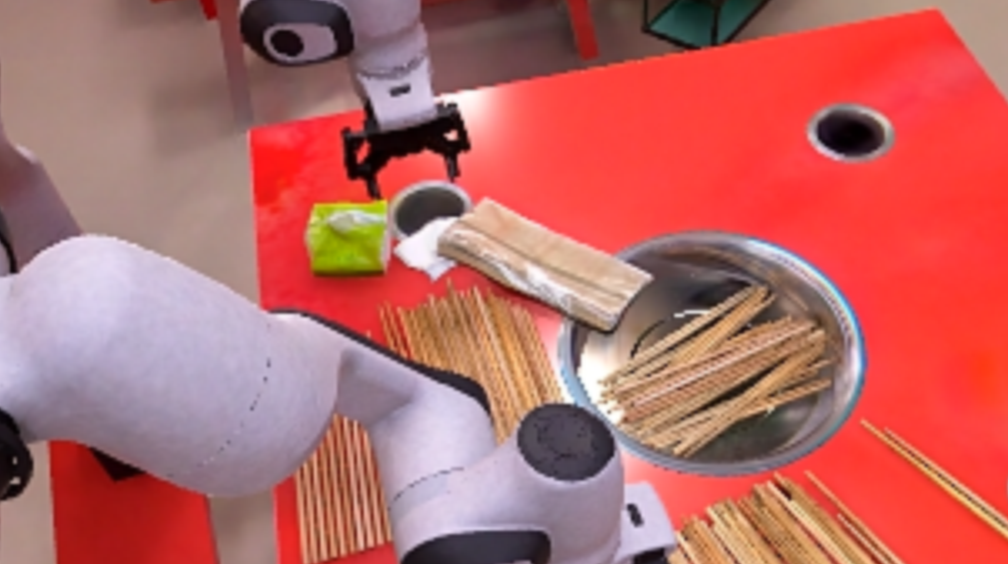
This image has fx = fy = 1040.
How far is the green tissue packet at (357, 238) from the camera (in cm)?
134.2
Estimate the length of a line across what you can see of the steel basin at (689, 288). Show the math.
True size ≈ 37.6 cm
Edges: (557, 353), (867, 353)
Apparent size = 867 − 557 = 310 px
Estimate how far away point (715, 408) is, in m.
1.285
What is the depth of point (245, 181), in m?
2.556
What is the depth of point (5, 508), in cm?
203.3
